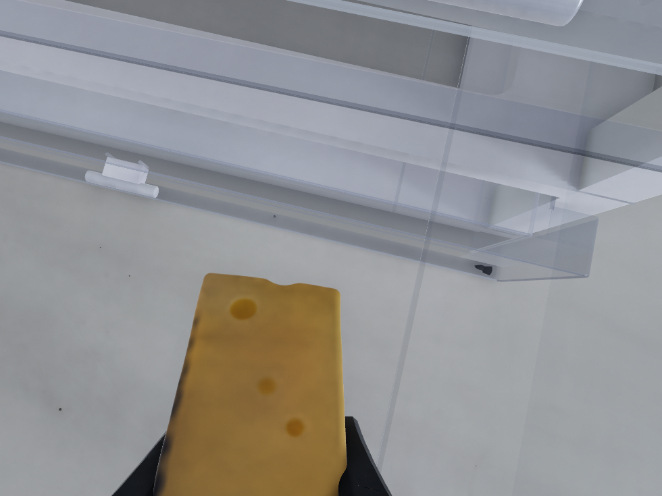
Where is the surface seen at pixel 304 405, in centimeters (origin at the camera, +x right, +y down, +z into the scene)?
(-0.5, 3.2, 9.1)

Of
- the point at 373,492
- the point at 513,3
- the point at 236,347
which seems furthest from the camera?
the point at 236,347

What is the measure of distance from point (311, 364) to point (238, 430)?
0.067 ft

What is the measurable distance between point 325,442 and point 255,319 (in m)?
0.032

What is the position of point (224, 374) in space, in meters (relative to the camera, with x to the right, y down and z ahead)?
(-0.022, 0.026, 0.093)

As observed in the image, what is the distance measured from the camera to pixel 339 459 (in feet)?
0.274

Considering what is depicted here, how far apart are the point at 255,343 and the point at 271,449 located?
23 mm

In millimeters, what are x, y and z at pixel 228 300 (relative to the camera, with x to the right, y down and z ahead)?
(-25, 13, 107)

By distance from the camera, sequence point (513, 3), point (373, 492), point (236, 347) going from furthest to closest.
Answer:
point (236, 347)
point (373, 492)
point (513, 3)

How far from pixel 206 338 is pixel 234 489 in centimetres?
3.2

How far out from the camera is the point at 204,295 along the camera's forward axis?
0.108 meters

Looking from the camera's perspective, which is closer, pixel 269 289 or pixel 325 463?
pixel 325 463

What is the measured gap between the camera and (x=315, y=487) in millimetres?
80

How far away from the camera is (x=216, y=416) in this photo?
8.7 centimetres

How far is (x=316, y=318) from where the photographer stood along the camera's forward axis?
10.5 cm

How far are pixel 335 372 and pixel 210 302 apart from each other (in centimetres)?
3.4

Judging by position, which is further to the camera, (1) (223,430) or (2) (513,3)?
(1) (223,430)

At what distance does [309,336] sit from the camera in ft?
0.334

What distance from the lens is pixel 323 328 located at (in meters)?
0.104

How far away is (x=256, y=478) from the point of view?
80 millimetres

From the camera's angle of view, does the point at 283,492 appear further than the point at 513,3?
Yes

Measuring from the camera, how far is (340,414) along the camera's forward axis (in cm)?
9.0
